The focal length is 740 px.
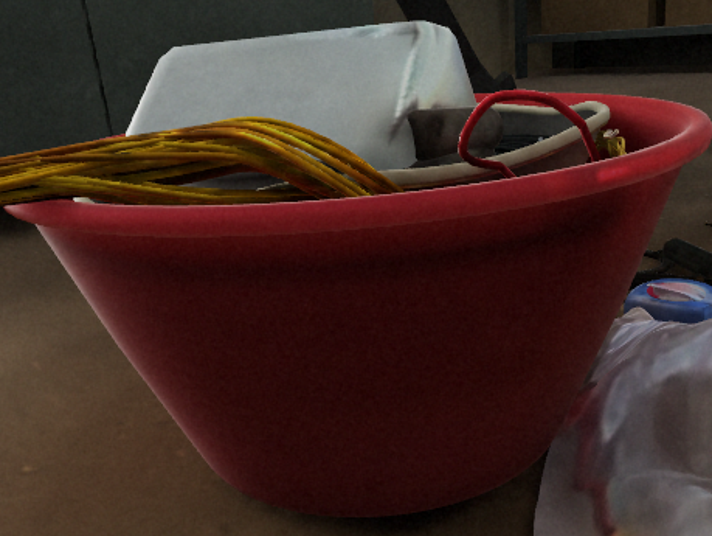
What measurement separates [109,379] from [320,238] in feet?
1.13

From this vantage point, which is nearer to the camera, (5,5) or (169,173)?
(169,173)

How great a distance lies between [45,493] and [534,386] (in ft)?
0.88

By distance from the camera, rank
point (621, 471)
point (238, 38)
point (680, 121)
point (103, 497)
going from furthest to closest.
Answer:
1. point (238, 38)
2. point (103, 497)
3. point (680, 121)
4. point (621, 471)

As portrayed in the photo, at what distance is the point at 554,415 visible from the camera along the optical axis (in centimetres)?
35.0

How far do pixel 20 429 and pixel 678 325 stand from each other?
408 millimetres

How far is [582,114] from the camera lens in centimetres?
45.6

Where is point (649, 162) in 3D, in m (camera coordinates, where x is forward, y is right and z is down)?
(0.262, 0.105, -0.037)

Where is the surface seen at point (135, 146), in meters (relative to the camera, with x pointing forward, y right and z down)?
(0.268, -0.078, -0.043)

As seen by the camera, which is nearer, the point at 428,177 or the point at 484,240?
the point at 484,240

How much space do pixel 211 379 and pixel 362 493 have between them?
8.9 centimetres

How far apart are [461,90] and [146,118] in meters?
0.15

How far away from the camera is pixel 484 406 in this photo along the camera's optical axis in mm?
306

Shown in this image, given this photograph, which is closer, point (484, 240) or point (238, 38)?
point (484, 240)

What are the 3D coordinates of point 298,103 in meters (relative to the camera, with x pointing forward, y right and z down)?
(0.333, -0.025, -0.073)

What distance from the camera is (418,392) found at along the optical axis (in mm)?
289

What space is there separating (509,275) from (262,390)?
4.23 inches

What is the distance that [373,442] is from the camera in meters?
0.31

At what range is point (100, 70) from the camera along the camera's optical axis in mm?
1015

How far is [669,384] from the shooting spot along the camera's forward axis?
0.38 m

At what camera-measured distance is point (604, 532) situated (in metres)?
0.30

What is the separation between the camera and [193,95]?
35.5 cm

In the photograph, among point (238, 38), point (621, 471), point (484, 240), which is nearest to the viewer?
point (484, 240)
